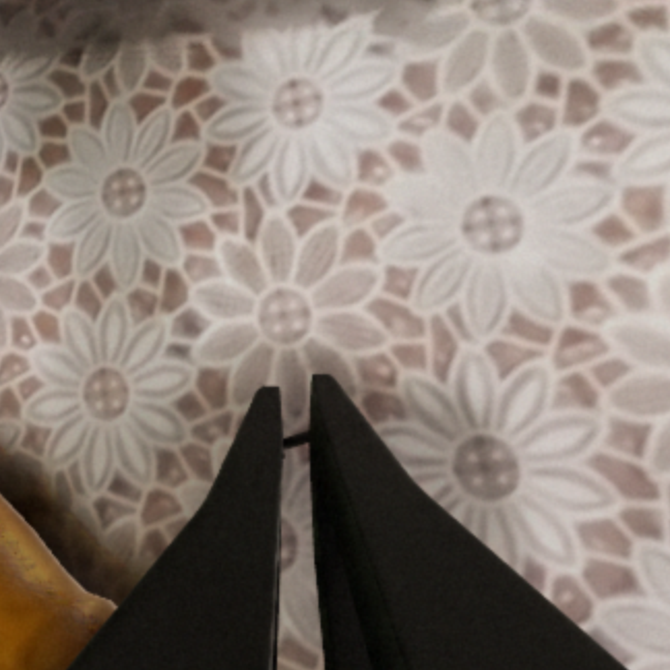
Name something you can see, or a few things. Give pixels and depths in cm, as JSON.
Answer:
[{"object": "yellow screwdriver", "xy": [13, 604], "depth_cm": 11.1}]

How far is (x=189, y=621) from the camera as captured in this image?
5.6 cm

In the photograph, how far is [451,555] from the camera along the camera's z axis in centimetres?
6.1

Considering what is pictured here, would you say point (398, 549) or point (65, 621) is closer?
point (398, 549)

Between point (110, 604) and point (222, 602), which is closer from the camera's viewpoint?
point (222, 602)

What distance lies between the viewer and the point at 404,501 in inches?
2.72

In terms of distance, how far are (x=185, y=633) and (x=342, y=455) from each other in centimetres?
2.8

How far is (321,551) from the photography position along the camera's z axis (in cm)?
9.4

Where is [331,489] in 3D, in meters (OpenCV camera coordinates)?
(-0.001, 0.017, 0.081)

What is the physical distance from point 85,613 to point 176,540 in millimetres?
59

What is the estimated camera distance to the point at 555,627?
0.054m

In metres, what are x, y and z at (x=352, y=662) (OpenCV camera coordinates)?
(0.001, 0.037, 0.088)

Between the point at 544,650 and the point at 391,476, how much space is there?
0.080 feet

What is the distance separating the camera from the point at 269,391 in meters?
0.101

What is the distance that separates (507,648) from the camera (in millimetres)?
52

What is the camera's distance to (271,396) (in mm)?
100
